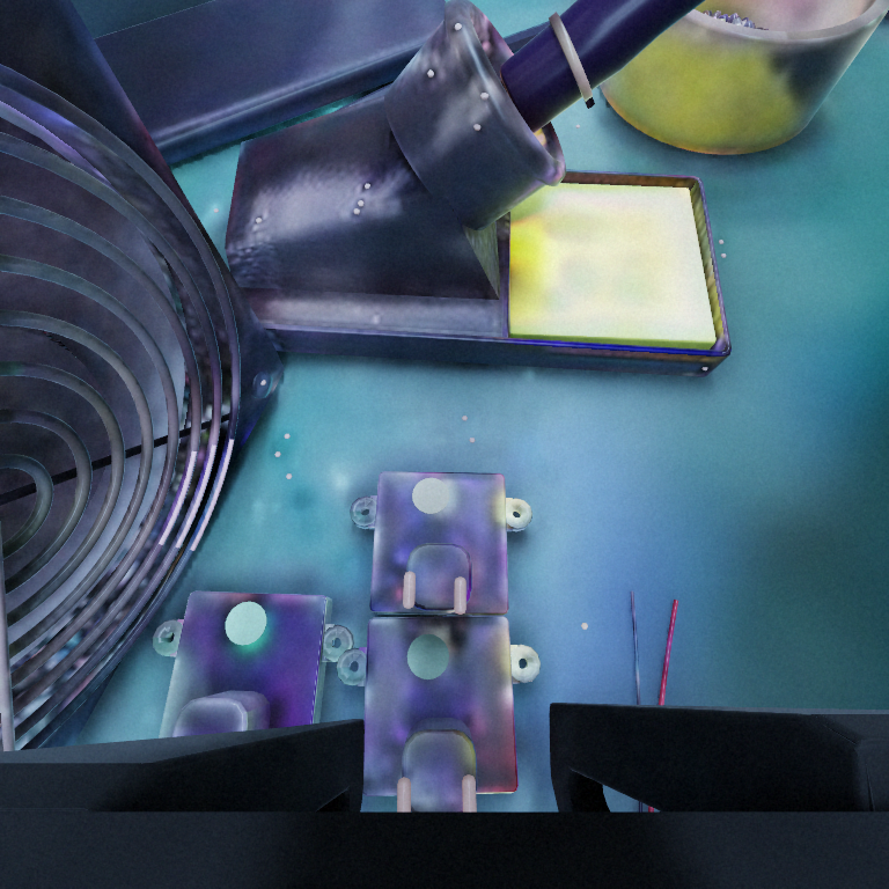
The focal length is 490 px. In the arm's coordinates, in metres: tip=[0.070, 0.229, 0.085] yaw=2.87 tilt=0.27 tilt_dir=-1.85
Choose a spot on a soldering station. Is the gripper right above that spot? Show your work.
Soldering station: at (401, 176)
Going straight down, the gripper lands at: (455, 733)
Error right in the image: about -0.013 m
Error up in the image: about 0.129 m
Image right, in the arm's axes = (cos(yaw), sin(yaw)) = (cos(2.87), sin(2.87)) = (-0.963, 0.268)
Image up, in the arm's axes = (-sin(yaw), cos(yaw)) = (-0.268, -0.963)
Move = error right * image right + error up * image up = -0.013 * (-0.963, 0.268) + 0.129 * (-0.268, -0.963) = (-0.022, -0.128) m
Goal = tip + move = (0.070, 0.229) + (-0.022, -0.128) = (0.048, 0.101) m
Length of the move = sqrt((-0.022)^2 + (-0.128)^2) = 0.130 m
Lined up (within 0.02 m)? 0.130 >= 0.02, so no
